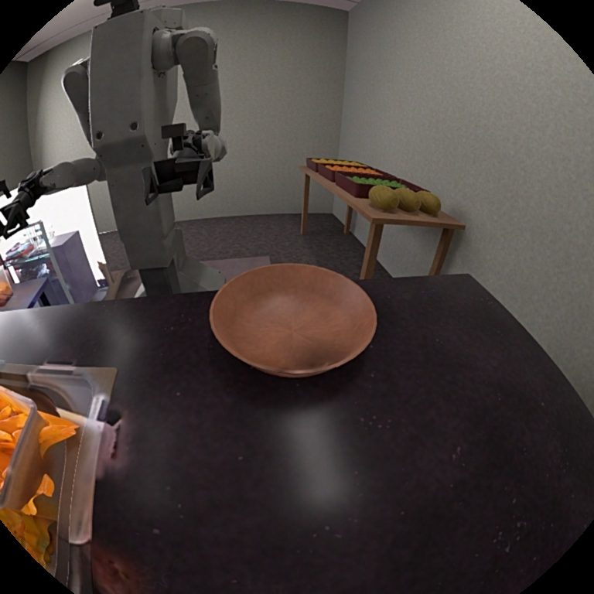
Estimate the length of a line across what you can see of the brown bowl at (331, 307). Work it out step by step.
True span ≈ 17.9 cm
Edges: (209, 320), (376, 320)
Apparent span = 376 - 209 = 167 px
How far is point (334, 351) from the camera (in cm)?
27.5
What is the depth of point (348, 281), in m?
0.33
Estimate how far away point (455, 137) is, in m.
1.10
